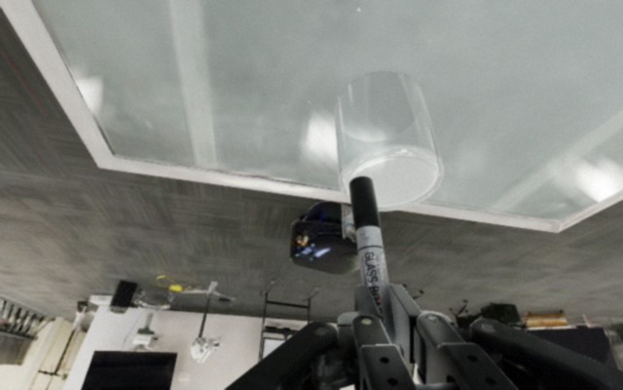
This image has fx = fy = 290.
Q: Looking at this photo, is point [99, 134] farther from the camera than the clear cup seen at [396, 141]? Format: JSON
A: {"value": true}
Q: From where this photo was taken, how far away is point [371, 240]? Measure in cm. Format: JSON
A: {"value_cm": 17.2}
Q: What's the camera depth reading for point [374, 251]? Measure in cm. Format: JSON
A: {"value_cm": 16.8}
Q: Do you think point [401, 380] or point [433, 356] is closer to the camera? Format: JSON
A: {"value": "point [401, 380]"}
